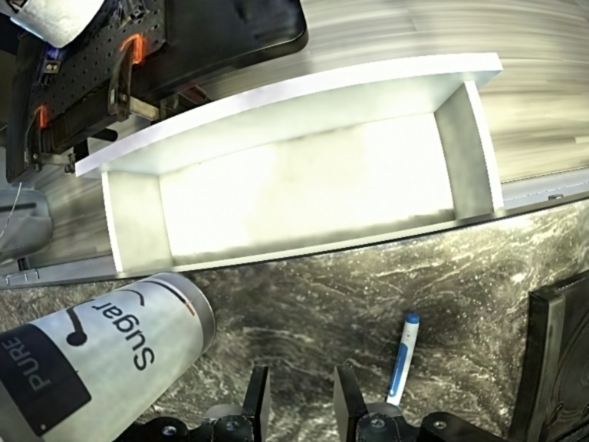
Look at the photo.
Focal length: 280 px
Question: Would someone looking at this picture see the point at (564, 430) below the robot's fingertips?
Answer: yes

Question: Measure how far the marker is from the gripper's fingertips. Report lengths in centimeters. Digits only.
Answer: 11

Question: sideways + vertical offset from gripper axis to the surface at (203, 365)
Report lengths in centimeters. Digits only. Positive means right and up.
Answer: -8, -5

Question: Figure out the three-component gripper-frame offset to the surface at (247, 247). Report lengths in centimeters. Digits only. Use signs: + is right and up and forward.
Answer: -7, 3, 29

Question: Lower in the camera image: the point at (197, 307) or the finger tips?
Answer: the finger tips

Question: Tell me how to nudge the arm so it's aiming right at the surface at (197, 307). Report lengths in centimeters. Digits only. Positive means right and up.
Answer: -7, 1

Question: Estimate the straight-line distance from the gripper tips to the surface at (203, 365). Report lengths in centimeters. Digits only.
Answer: 14

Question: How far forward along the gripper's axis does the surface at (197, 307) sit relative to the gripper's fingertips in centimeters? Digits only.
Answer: 8

